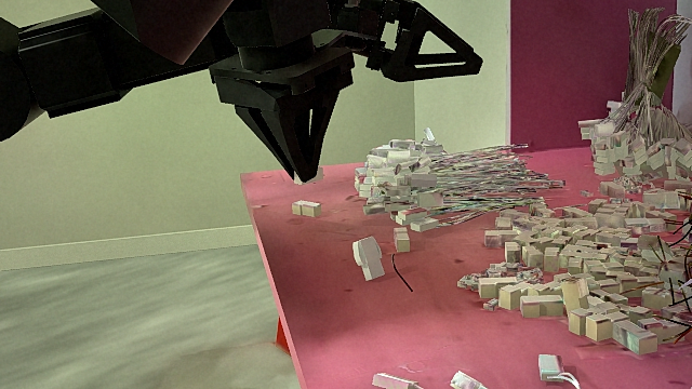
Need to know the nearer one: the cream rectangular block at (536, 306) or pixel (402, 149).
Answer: the cream rectangular block at (536, 306)
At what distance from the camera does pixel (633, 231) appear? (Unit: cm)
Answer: 67.2 centimetres
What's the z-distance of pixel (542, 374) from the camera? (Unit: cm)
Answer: 45.0 centimetres
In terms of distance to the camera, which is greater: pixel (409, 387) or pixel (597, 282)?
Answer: pixel (597, 282)
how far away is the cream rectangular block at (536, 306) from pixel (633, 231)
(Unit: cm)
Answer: 17.9 centimetres
